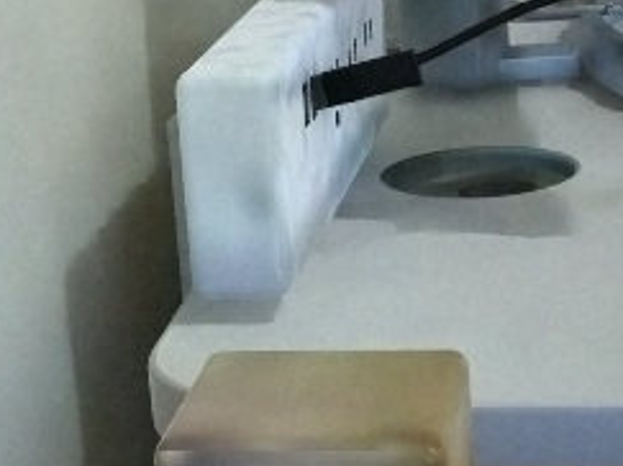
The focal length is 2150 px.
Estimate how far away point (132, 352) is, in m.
0.705
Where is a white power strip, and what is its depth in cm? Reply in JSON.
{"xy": [242, 216], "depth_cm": 59.6}
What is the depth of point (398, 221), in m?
0.693
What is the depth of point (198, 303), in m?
0.630
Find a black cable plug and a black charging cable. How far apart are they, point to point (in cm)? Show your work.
Black cable plug: pixel (329, 83), depth ≈ 63.5 cm
Black charging cable: pixel (424, 55), depth ≈ 62.9 cm
Difference across the image ≈ 2.8 cm
Depth difference = 63.5 − 62.9 = 0.6 cm
Total distance = √(difference across the image² + depth difference²) = √(2.8² + 0.6²) = 2.9 cm
